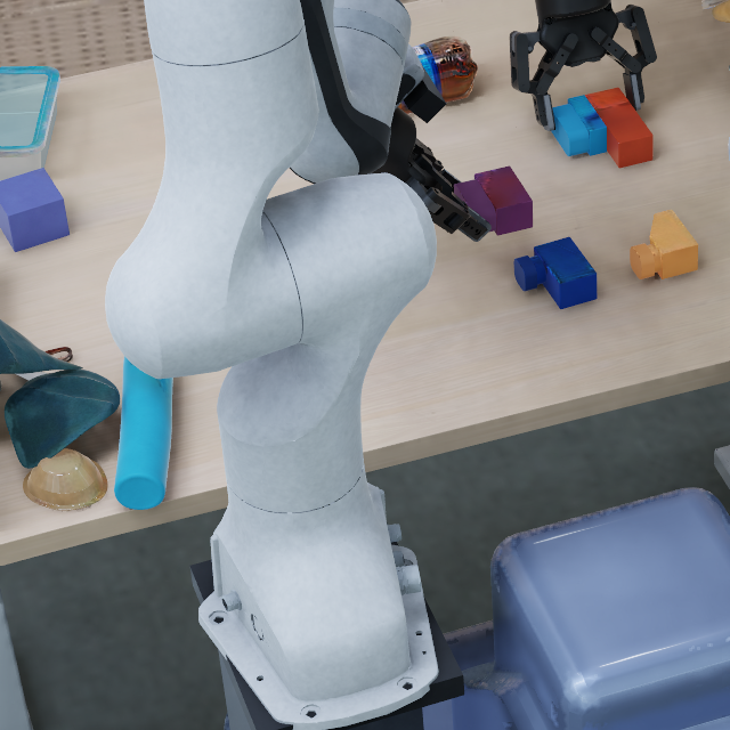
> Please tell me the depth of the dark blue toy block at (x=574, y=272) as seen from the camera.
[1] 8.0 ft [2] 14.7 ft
1
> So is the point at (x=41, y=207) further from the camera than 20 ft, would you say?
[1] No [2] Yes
1
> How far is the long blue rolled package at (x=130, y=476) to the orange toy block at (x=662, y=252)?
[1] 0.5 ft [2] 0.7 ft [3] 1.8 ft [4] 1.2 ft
3
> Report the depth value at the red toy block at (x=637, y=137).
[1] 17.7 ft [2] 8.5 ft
2
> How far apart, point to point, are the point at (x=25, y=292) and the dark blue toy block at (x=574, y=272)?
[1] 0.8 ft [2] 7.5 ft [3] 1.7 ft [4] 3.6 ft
3
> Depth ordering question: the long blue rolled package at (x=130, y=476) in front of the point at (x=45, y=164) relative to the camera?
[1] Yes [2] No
1
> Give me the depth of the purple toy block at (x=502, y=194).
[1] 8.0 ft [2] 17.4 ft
1
